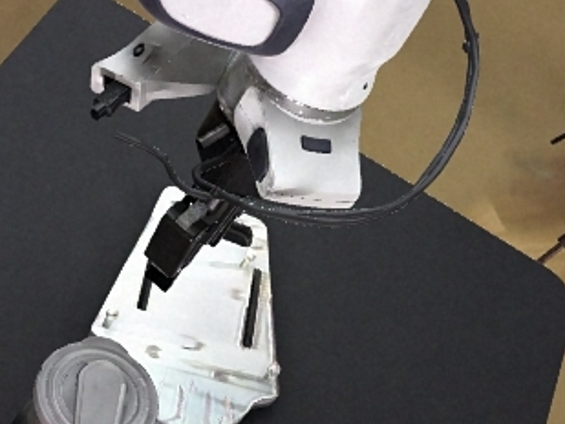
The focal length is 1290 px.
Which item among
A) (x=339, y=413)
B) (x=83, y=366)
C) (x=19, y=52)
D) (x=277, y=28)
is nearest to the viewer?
(x=277, y=28)

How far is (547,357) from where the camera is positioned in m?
1.426

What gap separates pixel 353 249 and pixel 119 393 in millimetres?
566

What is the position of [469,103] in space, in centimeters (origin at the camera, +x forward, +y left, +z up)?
(78.2, -11.2, 6.5)

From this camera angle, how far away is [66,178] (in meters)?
1.292

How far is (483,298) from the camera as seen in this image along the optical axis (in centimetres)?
144.0

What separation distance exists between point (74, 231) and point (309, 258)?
259 mm

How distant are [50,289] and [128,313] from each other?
0.254 feet

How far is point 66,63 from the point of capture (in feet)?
4.562

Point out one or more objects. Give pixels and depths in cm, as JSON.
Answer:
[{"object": "round lid", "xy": [83, 401], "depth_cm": 86.0}]

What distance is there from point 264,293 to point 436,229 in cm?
28.2

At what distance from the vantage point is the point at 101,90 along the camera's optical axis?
816mm

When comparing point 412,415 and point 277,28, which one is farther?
point 412,415

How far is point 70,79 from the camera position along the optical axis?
1.378m

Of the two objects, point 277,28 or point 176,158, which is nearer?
point 277,28

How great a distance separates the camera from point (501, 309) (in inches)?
56.77

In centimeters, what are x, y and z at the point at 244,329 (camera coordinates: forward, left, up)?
(124.3, 3.7, -11.4)

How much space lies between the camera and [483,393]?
135.2 centimetres
